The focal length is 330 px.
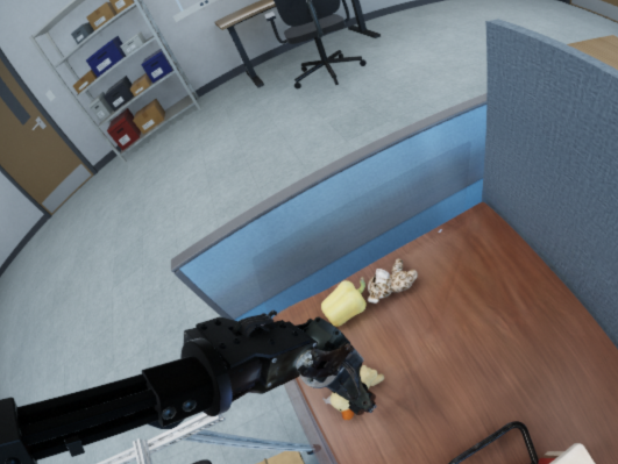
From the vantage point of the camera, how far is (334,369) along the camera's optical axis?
0.850 feet

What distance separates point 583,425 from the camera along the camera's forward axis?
0.236 meters

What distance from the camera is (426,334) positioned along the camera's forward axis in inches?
15.42

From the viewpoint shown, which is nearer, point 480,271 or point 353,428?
point 353,428

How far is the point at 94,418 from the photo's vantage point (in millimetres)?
118

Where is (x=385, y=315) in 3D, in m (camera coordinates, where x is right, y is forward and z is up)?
(0.105, 0.430, -0.115)

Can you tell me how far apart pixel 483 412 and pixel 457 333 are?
0.110 metres

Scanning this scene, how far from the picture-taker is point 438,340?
0.381m

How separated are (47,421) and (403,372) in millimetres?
378

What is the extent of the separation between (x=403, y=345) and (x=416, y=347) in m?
0.017

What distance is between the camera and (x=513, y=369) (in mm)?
318

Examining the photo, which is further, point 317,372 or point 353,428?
point 353,428

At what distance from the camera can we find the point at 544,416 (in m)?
0.267

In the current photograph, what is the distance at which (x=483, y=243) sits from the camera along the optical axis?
44.0 cm

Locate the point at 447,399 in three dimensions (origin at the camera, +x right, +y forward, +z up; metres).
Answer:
(0.163, 0.330, -0.201)

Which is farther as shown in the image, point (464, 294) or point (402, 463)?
point (464, 294)

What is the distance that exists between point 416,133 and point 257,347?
0.459 metres
